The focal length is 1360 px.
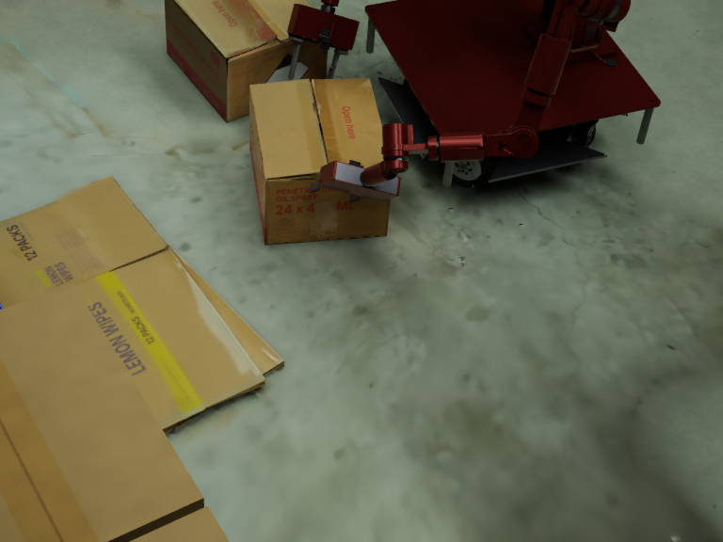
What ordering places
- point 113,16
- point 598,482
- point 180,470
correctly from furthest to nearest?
point 113,16 → point 598,482 → point 180,470

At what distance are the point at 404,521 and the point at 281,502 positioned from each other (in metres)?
0.25

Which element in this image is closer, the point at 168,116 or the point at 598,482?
the point at 598,482

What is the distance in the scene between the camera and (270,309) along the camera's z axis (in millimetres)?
3098

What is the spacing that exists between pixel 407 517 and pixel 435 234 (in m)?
0.81

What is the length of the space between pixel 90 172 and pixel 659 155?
4.791ft

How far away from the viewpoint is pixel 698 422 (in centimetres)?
295.0

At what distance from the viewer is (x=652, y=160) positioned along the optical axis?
352.4cm

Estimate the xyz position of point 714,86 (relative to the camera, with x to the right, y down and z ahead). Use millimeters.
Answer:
(977, -511, 3749)

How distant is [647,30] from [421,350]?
1405mm

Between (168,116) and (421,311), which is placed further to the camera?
(168,116)

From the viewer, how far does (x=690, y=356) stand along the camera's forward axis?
3079 millimetres

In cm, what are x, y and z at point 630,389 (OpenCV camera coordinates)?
(59.5, 26.2, 300.3)

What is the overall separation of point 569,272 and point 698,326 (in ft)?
1.07

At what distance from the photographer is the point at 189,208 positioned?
3302 millimetres

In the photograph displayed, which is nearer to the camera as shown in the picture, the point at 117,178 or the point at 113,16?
the point at 117,178

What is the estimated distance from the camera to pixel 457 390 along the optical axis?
2.97 m

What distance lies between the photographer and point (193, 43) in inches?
138.23

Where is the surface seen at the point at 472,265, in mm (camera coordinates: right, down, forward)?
(263, -12, 3229)

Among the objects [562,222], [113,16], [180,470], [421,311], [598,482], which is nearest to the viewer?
[180,470]

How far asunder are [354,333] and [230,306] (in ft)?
0.96

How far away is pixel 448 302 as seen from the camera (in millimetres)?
3145

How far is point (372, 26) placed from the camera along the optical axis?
3.50 metres
